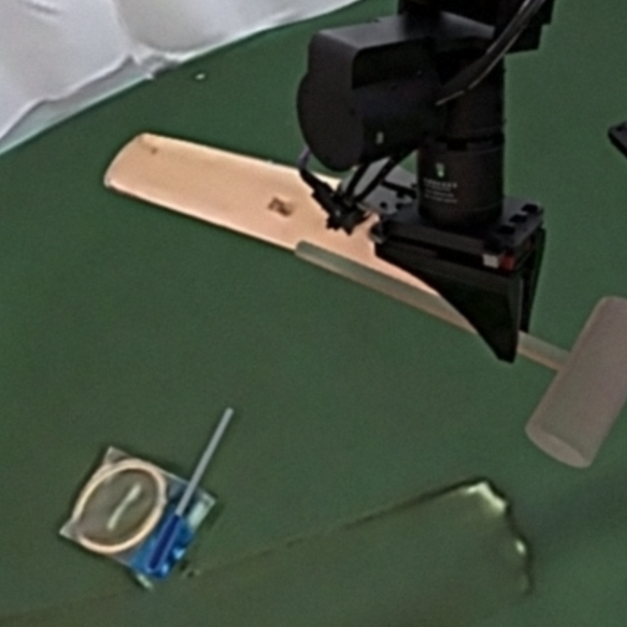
Between the mallet at 567,417 and the spot at 184,146, the one closer to the camera is the mallet at 567,417.
Between the spot at 426,227 and the spot at 84,511, the one closer to the camera is the spot at 426,227.
Between the spot at 149,514 and the spot at 345,242, the one closer to the camera is the spot at 149,514.
Between the spot at 81,504 and the spot at 624,136, the one closer to the camera is the spot at 81,504.
The actual distance between the mallet at 567,417 and the spot at 81,504 is close to 48.9 cm.
The vector from the spot at 84,511 to the spot at 624,136 has a length of 78.8 cm.
The distance from the spot at 184,146 to the spot at 345,242 is 35.0 cm.
